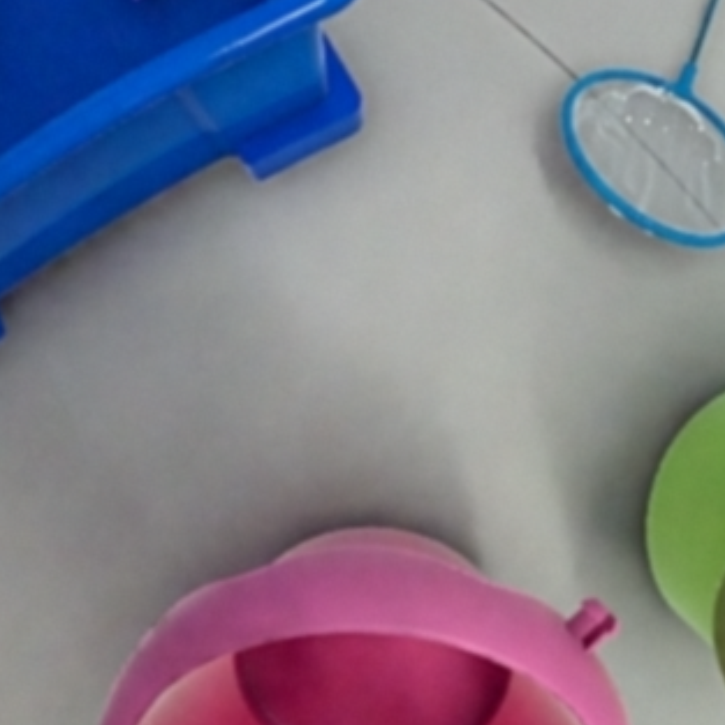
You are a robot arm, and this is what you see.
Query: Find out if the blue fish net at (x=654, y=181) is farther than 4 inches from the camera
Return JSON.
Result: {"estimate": true}
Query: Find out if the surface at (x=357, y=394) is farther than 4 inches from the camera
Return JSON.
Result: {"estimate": true}
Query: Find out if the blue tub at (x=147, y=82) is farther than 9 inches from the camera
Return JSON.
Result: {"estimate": false}
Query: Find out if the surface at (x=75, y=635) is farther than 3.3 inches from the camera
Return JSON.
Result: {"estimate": true}
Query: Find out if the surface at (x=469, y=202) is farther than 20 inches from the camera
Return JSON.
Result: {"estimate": false}
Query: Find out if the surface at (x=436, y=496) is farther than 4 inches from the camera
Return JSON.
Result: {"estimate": true}
